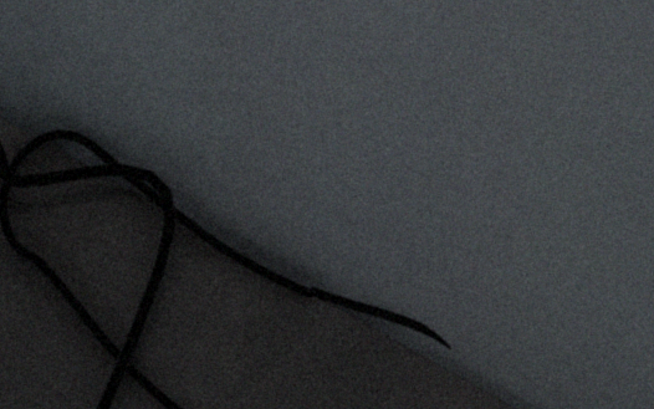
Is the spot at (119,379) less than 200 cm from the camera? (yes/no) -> Yes
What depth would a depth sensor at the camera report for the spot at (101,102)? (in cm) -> About 116.0 cm
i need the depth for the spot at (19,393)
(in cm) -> About 113.5 cm
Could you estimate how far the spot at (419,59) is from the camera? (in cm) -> About 103.3 cm
